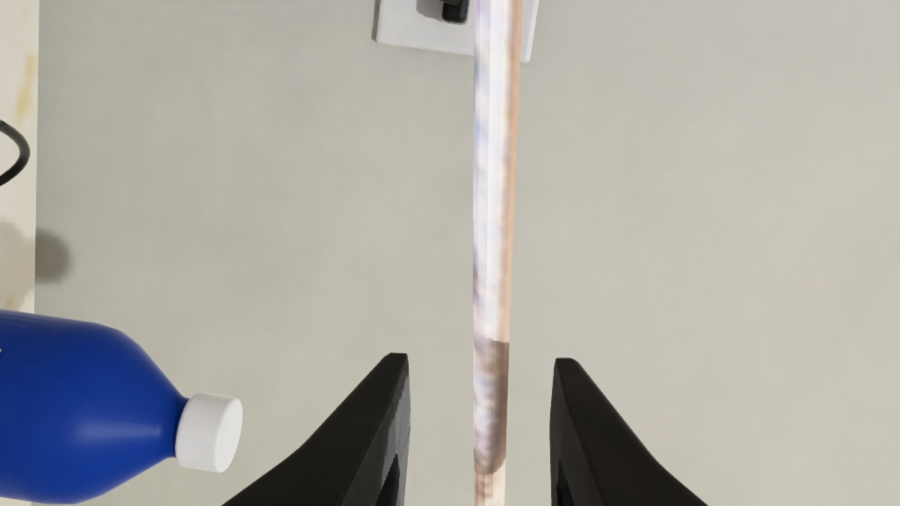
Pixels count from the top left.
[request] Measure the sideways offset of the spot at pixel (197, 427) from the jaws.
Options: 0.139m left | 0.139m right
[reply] 0.139m left
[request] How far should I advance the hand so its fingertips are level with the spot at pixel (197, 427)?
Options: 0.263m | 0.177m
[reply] 0.177m
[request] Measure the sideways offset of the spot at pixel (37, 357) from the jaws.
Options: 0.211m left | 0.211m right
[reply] 0.211m left
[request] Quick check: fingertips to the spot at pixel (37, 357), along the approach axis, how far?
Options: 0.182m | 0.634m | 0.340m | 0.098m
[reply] 0.182m
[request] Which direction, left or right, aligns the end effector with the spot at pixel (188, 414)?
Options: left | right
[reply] left
